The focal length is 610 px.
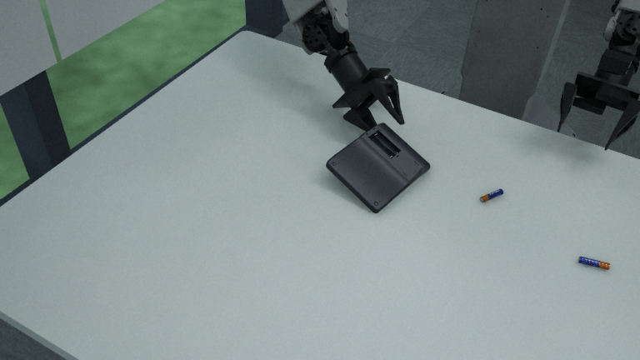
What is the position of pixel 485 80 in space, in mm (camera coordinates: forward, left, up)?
(1479, -401, 242)

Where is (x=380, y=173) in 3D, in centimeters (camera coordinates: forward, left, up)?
(99.6, -9.9, 1.0)

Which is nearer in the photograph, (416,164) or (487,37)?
(416,164)

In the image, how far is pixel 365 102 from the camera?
109.1 cm

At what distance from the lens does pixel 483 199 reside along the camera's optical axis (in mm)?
990

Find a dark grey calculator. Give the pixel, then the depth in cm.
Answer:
[378, 167], 100.1 cm

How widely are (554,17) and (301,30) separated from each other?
1.882ft

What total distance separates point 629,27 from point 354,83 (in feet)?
1.559

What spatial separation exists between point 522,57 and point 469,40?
0.422ft

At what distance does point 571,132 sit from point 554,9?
65.2 cm

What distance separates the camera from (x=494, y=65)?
4.736 ft

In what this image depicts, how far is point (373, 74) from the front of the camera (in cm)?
104.3

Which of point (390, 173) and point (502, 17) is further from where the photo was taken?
point (502, 17)

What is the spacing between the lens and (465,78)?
1.503 metres

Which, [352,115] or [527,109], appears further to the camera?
[527,109]

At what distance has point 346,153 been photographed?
1002 millimetres

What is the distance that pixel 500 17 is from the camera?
136.7 centimetres

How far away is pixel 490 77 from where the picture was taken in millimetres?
1468
